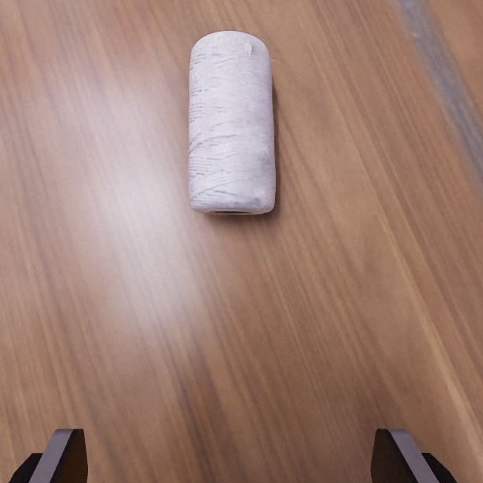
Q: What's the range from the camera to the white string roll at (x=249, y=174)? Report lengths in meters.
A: Approximately 0.170m.
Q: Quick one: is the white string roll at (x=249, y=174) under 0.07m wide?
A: Yes
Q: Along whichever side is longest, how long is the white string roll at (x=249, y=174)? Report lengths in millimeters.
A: Estimated 99mm.
